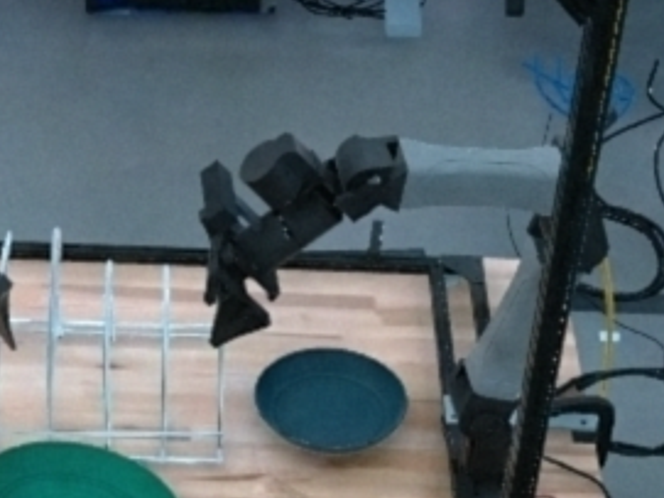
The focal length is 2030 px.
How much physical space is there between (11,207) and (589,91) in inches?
103.07

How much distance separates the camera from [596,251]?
2269 millimetres

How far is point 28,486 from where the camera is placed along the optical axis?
2.40m

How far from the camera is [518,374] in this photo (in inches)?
93.94

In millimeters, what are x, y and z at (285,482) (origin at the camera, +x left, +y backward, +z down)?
(56, -2481, 284)

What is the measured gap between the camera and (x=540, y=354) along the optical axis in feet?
6.43

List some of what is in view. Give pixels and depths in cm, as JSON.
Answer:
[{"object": "dark blue plate", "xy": [334, 420], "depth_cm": 257.0}]

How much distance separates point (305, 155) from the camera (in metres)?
2.17

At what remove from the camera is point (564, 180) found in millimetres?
1846

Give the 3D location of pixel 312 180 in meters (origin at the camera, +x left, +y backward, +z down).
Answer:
(0.021, -2.176, -0.073)

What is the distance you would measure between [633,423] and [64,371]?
1.53 meters

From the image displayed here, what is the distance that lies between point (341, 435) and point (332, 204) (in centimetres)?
44.0

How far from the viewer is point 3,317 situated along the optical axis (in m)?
2.30

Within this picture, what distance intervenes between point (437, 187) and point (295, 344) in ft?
1.80

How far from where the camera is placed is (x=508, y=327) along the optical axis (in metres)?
2.35
